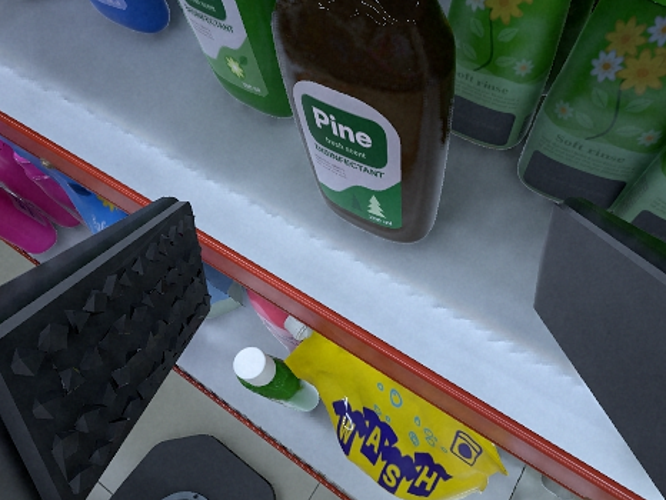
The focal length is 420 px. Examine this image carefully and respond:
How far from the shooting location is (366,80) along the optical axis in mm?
145

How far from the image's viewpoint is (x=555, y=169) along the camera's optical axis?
0.222 meters

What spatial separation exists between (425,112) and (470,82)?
0.349 feet

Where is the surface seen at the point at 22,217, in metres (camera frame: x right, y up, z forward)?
(-0.429, 0.041, 0.650)

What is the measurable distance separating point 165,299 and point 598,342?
0.073 meters

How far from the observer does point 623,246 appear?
0.195ft

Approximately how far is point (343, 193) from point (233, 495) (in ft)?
3.743

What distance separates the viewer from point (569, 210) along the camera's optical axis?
0.076 meters

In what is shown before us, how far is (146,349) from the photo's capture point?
68mm

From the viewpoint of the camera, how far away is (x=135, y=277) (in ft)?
0.221

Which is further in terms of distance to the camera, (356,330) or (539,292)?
(356,330)

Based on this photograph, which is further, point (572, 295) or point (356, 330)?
point (356, 330)

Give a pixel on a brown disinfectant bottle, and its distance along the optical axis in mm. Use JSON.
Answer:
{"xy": [400, 59], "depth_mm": 137}

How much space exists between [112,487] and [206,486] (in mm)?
290

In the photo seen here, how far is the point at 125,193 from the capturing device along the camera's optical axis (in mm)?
272

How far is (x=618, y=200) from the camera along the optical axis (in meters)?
0.220

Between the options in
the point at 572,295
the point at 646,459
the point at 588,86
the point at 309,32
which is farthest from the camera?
the point at 588,86

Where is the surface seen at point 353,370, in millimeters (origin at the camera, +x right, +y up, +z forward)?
(19, -103, 352)
